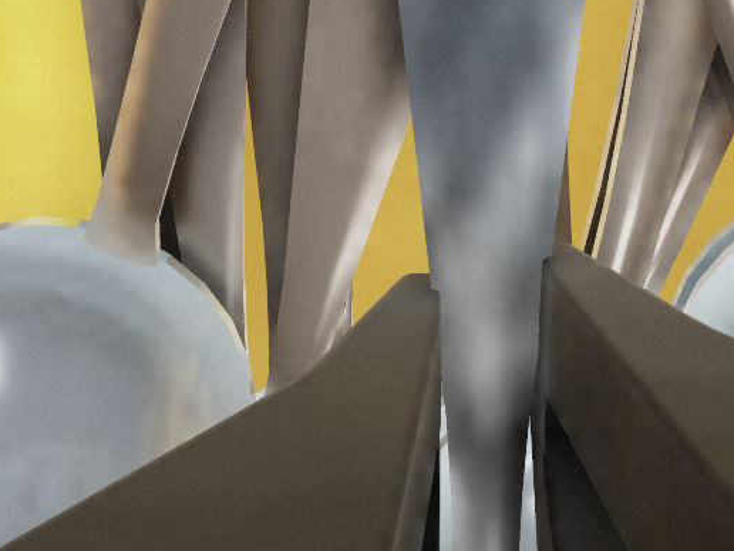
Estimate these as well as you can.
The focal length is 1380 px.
By my estimate, the spot at pixel (545, 323) is 101 millimetres from the camera.
In the real scene, the spot at pixel (131, 332) and the spot at pixel (182, 80) are separated by 52 millimetres, point to point.
Of the two, the spot at pixel (463, 171) and the spot at pixel (352, 148), the one nearest the camera is the spot at pixel (463, 171).
The spot at pixel (545, 323) and the spot at pixel (552, 379) are 6 millimetres apart.
Measured from the camera, the closer of the spot at pixel (182, 80) and the spot at pixel (131, 332) is the spot at pixel (182, 80).
